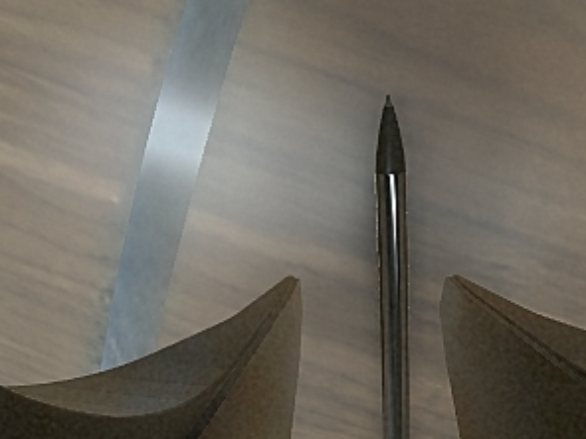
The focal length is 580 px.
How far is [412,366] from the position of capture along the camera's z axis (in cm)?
16.7

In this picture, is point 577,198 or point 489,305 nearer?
point 489,305

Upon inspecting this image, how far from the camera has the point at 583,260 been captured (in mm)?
154

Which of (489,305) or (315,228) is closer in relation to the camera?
(489,305)

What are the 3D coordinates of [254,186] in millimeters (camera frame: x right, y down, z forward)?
(-10, -9, 156)

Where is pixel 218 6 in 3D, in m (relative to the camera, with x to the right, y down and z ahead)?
(-0.020, -0.055, 0.143)

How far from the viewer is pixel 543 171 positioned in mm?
148

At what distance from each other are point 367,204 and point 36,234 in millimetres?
99

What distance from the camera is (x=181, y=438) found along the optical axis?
4.2 centimetres

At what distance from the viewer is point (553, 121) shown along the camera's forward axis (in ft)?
0.473

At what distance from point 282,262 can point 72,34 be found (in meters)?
0.087

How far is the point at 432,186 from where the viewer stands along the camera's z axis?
15.2 cm

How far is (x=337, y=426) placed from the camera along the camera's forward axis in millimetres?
175

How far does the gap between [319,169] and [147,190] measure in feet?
0.159

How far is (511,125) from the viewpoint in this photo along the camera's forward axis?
0.145 m

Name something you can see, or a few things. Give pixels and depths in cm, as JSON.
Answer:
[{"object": "dark pen", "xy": [394, 283], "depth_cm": 15.2}]

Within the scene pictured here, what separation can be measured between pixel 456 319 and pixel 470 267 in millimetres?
57
